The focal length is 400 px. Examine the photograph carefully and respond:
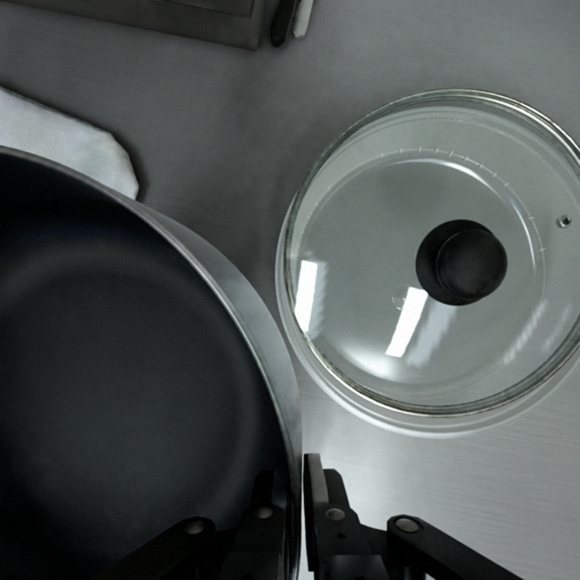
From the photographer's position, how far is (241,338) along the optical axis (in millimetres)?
224

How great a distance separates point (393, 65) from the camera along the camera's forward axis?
0.361 m

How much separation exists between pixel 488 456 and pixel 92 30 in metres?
0.537

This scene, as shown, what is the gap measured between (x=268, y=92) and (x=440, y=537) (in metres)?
0.362

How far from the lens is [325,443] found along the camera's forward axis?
0.371m

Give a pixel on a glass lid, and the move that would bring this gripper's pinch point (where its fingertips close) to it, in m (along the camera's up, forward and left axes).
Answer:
(417, 217), offset (0.123, 0.119, -0.085)

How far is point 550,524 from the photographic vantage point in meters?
0.374

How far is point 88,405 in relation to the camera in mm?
235

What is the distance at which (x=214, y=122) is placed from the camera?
36.2 cm

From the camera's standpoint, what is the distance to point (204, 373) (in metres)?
0.228

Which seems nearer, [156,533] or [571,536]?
[156,533]

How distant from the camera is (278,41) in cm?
34.6

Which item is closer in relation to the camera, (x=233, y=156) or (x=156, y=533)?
(x=156, y=533)

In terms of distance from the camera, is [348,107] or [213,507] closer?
[213,507]

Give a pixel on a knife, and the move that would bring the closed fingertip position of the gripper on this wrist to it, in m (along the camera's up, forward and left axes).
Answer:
(278, 28), offset (0.301, 0.190, 0.013)

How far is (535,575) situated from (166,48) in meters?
0.601

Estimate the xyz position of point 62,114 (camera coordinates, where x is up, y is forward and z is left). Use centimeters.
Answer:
(15.8, 35.5, 20.4)

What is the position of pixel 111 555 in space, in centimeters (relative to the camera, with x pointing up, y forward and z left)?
(-15.8, 23.5, 10.6)

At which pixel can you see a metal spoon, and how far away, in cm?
(302, 25), 35.6 cm

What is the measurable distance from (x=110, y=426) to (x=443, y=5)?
438 millimetres
